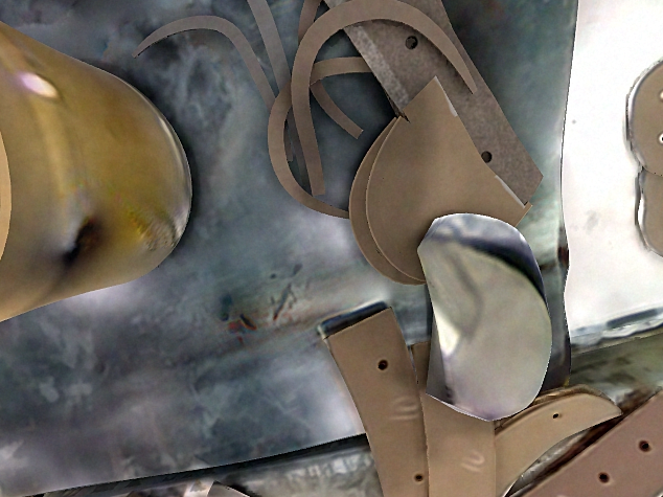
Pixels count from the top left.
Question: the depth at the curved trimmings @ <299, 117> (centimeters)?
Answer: approximately 13.0 centimeters

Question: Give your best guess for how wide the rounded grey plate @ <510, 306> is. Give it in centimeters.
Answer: approximately 4.7 centimeters

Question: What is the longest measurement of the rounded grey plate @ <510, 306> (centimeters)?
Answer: approximately 8.2 centimeters

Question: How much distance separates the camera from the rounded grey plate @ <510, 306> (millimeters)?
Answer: approximately 135 millimeters

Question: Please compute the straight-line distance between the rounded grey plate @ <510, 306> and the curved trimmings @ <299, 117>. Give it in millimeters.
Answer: approximately 112 millimeters

